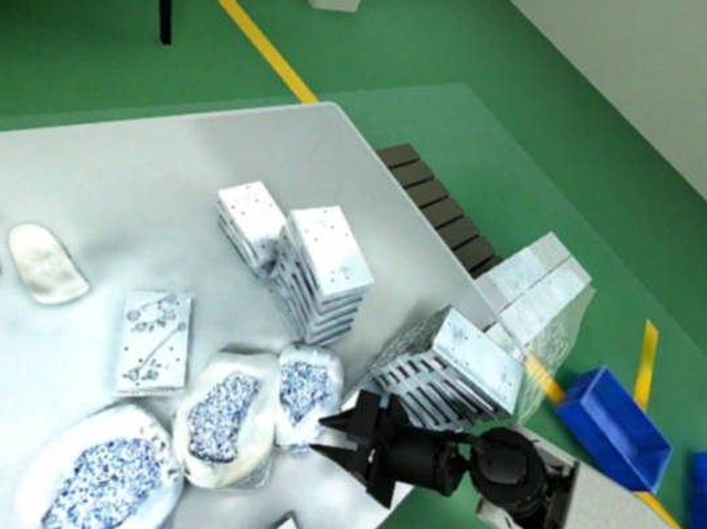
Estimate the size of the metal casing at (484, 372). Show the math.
Actual span ≈ 13.7 cm
Edges: (436, 331), (515, 398)
Apparent span = √((515 − 436)² + (398 − 331)²) = 104 px
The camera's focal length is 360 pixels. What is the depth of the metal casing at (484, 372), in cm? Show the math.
Distance from the camera = focal length × actual span / apparent span = 360 × 13.7 / 104 = 47.4 cm
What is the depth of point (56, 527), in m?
0.349
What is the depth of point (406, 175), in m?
1.994
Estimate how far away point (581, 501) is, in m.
0.322
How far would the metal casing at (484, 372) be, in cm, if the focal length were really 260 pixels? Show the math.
Distance from the camera = focal length × actual span / apparent span = 260 × 13.7 / 104 = 34.2 cm
